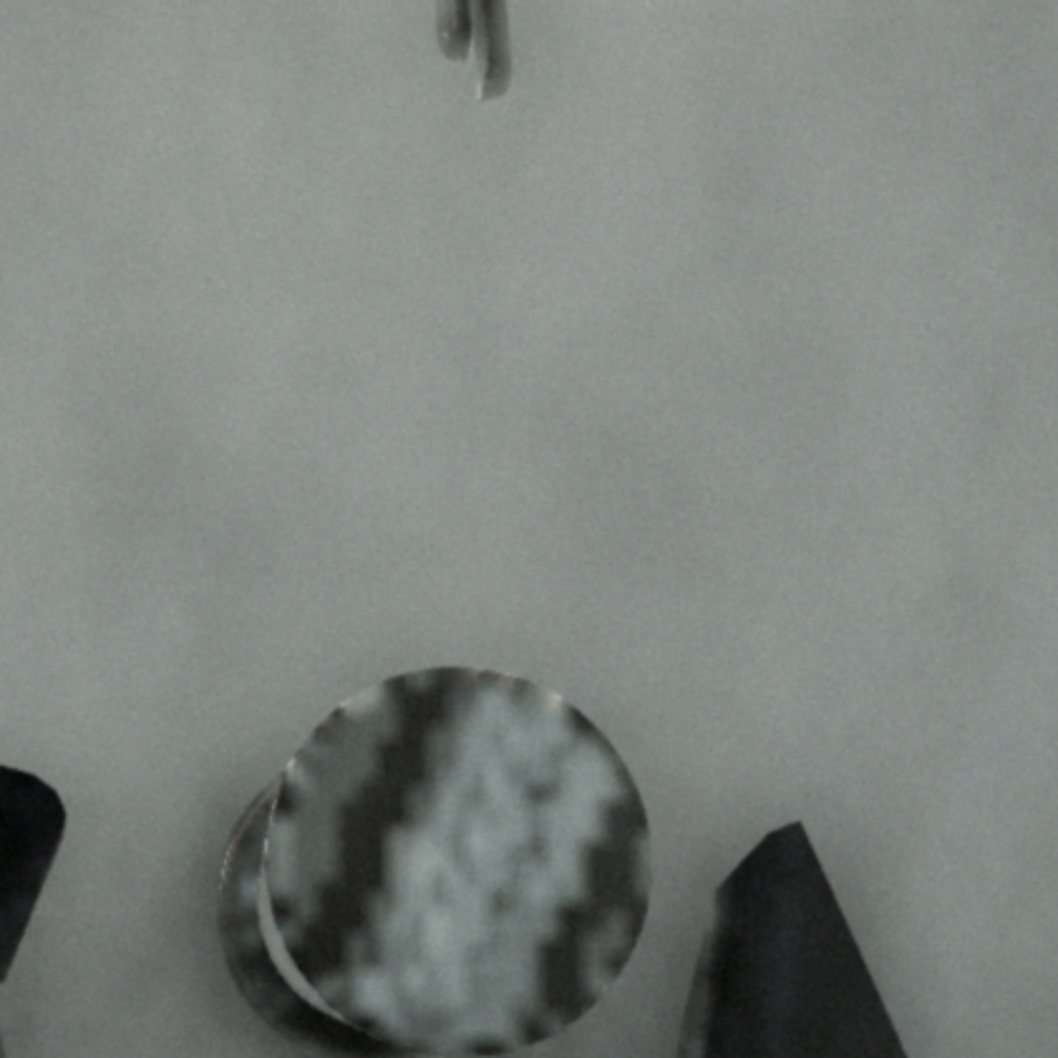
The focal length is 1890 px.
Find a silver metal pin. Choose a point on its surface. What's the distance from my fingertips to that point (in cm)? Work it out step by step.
Where the fingertips would meet: pixel (371, 895), depth ≈ 13.4 cm
Silver metal pin: pixel (449, 787), depth ≈ 9.7 cm
Forward = object depth − fingertip depth = 9.7 − 13.4 = -3.7 cm
Right of the fingertips ≈ 0.3 cm
Down from the fingertips ≈ -1.1 cm
Distance = √(forward² + right² + down²) = √((-3.7)² + 0.3² + (-1.1)²) = 3.9 cm
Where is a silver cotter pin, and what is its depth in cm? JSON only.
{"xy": [497, 71], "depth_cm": 10.6}
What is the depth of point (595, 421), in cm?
16.8
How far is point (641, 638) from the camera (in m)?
0.165
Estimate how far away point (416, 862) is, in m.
0.096
